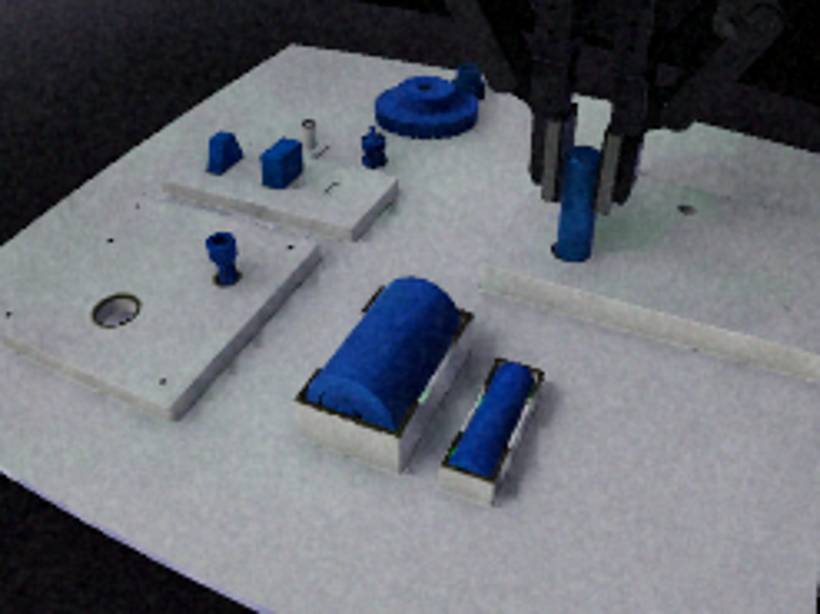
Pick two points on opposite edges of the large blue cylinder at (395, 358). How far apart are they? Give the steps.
Actual span ≈ 3.1 cm
Edge pixels: (355, 328), (428, 383)
Apparent span = √((428 - 355)² + (383 - 328)²) = 91 px
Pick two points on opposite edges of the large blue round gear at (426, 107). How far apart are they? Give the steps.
Actual span ≈ 6.0 cm
Edge pixels: (375, 107), (478, 107)
Apparent span = 478 - 375 = 103 px
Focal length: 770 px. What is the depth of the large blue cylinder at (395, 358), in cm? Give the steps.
Depth = focal length · actual span / apparent span = 770 · 3.1 / 91 = 26.2 cm
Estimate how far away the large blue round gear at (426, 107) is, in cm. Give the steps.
Depth = focal length · actual span / apparent span = 770 · 6.0 / 103 = 44.9 cm
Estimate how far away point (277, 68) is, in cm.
51.2
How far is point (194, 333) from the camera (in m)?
0.287
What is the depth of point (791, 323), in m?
0.297
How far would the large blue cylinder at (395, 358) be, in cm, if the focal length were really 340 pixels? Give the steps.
Depth = focal length · actual span / apparent span = 340 · 3.1 / 91 = 11.6 cm
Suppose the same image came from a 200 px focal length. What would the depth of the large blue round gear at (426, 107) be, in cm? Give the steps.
Depth = focal length · actual span / apparent span = 200 · 6.0 / 103 = 11.7 cm
